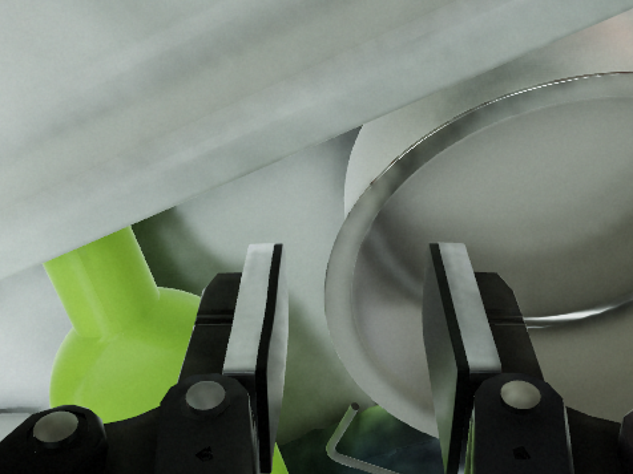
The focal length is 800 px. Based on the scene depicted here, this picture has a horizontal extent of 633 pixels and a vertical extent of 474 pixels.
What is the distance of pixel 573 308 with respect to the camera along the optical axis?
0.199 m

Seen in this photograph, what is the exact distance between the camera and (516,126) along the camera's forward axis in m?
0.166

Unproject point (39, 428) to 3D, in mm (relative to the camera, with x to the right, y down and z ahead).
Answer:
(-35, 24, 104)

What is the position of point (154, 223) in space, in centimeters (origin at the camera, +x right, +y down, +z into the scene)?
(-3.8, -0.3, 19.0)

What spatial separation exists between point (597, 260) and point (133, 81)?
0.372 ft

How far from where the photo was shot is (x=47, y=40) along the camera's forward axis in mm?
154

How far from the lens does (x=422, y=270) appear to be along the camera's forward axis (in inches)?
7.60

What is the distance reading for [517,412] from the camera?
0.345 feet

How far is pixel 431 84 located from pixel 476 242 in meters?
0.068

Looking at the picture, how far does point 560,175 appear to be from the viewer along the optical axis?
0.174m

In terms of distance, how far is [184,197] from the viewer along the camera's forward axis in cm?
14.4

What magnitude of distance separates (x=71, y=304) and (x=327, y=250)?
0.059m

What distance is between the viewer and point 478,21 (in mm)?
120

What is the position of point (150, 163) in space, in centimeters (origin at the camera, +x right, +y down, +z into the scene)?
(-2.9, -1.3, 14.0)

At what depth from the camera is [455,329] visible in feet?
0.402

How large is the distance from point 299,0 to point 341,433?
9.4cm
